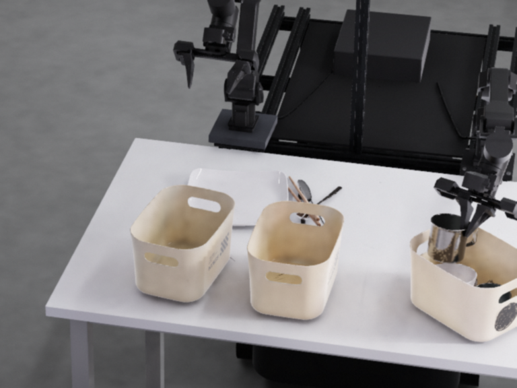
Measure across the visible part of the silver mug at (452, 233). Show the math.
Real size ~ 10.9 cm
Opposite edges: (449, 263), (455, 214)
Size in the image = sqrt((455 - 449)**2 + (263 - 214)**2) = 49 px
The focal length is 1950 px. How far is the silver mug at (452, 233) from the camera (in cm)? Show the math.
Distance from the camera = focal length * real size / size in the image = 1950 * 10.9 / 49 = 433.8 cm
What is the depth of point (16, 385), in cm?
514.3
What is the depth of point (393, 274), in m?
4.264
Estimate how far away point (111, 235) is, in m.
4.380
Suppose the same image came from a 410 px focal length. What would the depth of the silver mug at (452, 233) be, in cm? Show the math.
Distance from the camera = focal length * real size / size in the image = 410 * 10.9 / 49 = 91.2 cm
